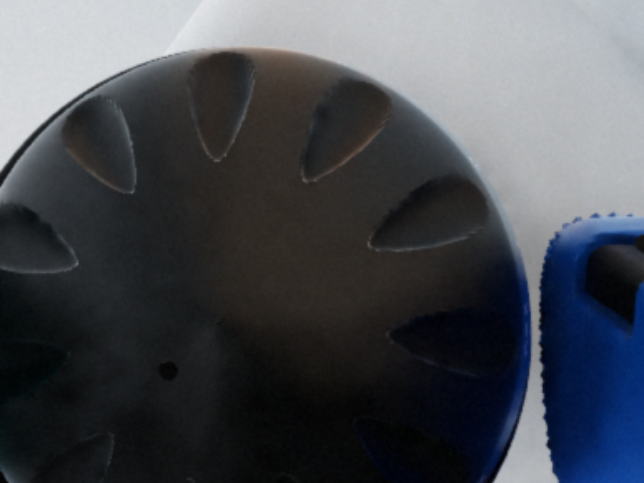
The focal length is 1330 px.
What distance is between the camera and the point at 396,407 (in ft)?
0.318

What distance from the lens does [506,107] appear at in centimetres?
16.5

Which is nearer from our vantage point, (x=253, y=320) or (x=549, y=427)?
(x=253, y=320)

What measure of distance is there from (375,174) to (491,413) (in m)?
0.021

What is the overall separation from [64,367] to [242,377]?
0.046 ft

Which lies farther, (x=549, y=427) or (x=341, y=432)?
(x=549, y=427)

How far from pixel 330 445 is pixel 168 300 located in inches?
0.62

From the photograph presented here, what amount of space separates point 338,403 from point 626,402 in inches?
0.90

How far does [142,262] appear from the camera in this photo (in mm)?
94

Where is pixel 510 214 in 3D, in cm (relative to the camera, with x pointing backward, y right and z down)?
(-16.4, 2.3, -0.3)

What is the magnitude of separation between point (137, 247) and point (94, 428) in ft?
0.045

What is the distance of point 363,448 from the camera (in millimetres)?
96

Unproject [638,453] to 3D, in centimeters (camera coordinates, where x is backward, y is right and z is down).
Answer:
(-10.1, 2.4, 1.6)

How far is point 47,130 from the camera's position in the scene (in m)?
0.109

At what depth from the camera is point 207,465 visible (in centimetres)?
9.5

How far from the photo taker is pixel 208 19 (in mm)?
168

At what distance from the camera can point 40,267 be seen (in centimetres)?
10.1

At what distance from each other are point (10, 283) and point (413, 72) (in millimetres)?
77

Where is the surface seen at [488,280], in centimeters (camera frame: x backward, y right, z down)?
(-10.3, 1.3, 0.3)

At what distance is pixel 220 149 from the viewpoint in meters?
0.099
